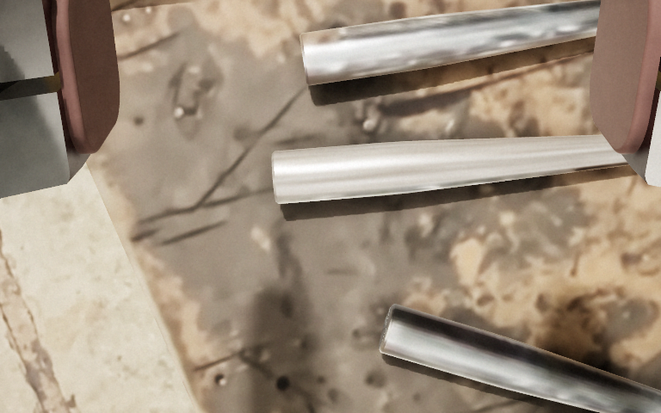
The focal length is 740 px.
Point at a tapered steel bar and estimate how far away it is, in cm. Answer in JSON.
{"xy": [373, 59], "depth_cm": 28.7}
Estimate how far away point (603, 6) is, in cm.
13.6
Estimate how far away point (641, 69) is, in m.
0.113
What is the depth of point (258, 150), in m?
0.309
